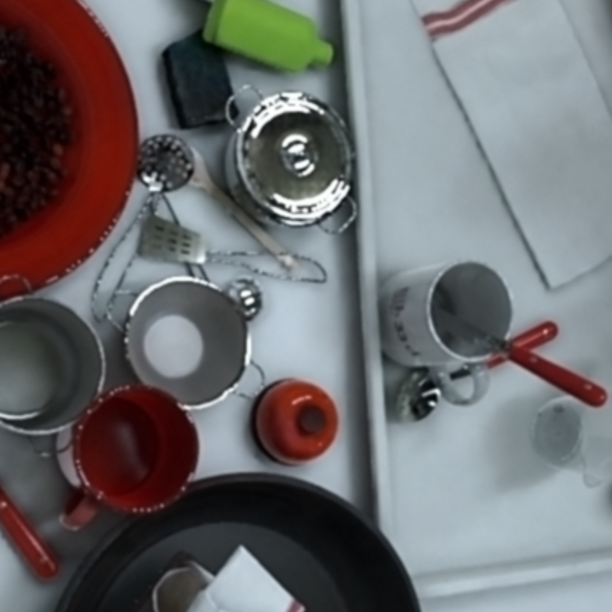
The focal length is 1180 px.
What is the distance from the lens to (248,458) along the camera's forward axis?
944 mm

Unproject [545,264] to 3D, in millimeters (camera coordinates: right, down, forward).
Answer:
(216, -37, 1063)

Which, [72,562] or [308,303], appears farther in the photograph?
[308,303]

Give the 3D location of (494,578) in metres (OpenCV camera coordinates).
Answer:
(0.164, 0.236, 0.995)

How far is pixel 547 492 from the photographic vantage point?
105.2 centimetres

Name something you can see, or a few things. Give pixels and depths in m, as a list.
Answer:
- red mug (141,470): 0.906 m
- silver metal container (4,365): 0.874 m
- white towel (584,187): 1.089 m
- small gray metal bowl (193,347): 0.926 m

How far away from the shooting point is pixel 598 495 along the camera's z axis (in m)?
1.075

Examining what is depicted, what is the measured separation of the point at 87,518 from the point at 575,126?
57.2cm

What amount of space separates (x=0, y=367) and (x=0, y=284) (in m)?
0.062

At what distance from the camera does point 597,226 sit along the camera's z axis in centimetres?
109.2

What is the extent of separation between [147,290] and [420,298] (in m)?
0.208

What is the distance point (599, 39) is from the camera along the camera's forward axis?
1.114 metres

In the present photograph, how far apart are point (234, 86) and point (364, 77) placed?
0.114 m

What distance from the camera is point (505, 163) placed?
1055 mm

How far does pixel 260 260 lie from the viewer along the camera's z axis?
0.964 m

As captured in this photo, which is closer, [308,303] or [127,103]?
[127,103]

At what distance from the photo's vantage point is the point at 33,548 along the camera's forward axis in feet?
2.815
